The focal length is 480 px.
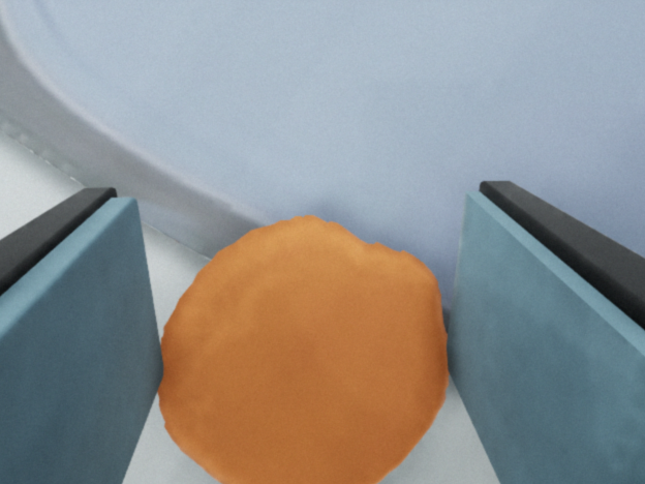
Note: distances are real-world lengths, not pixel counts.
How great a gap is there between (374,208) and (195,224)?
42 mm

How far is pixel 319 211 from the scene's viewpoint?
0.112 metres

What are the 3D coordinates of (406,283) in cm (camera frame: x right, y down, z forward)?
(1.3, 0.6, 7.4)

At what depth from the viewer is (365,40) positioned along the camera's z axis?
0.386 feet

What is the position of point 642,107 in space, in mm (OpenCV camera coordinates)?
(78, -33, 119)

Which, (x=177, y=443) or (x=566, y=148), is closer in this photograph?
(x=177, y=443)

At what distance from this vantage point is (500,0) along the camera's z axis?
4.74 inches

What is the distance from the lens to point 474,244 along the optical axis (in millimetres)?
62

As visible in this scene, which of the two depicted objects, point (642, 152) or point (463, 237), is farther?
point (642, 152)

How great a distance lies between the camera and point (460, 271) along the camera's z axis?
68mm

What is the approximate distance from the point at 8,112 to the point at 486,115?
0.371 ft

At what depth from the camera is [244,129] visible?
11.4cm

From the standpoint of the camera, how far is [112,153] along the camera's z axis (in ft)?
0.368

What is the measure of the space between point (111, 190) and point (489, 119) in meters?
0.090

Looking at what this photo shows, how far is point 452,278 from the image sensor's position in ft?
0.367

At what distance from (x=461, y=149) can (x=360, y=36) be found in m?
0.037
